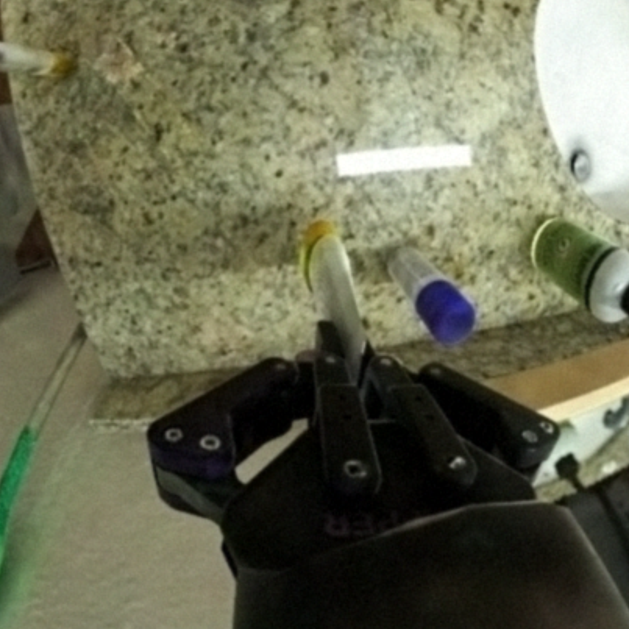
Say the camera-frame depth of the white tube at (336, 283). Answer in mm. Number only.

174

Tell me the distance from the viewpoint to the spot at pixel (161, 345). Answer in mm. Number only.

366

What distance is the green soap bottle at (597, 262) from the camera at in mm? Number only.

239

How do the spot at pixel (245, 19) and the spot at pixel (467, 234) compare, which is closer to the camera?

spot at pixel (245, 19)

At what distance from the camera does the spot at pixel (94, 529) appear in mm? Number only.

218

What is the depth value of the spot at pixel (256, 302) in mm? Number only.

348

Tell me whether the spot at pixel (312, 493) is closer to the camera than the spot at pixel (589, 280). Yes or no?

yes

